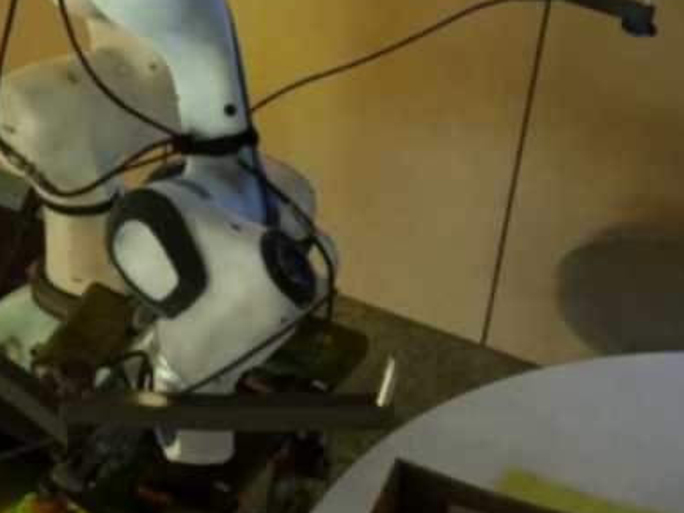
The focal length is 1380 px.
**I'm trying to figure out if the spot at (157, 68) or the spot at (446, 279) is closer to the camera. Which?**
the spot at (157, 68)

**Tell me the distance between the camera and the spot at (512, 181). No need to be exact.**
10 ft

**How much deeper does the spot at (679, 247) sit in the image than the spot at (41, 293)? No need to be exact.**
4 ft

